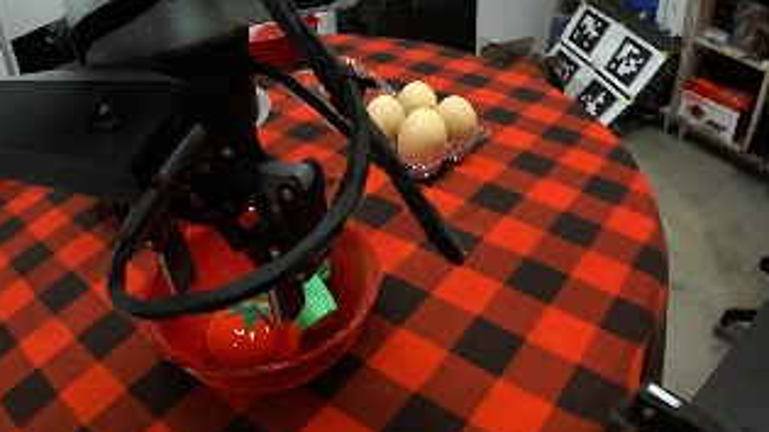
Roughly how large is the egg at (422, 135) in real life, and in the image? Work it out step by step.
True span ≈ 4.4 cm
Edge pixels: (422, 109), (422, 158)
Span in pixels = 158 - 109 = 49 px
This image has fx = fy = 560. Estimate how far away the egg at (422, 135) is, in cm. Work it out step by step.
Distance from the camera = focal length · true span / span in pixels = 560 · 4.4 / 49 = 50.3 cm
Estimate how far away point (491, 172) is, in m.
0.553
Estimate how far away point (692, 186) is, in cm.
193.8
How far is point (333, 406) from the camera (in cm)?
34.3
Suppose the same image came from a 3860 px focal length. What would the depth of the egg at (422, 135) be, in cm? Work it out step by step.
Distance from the camera = focal length · true span / span in pixels = 3860 · 4.4 / 49 = 346.6 cm
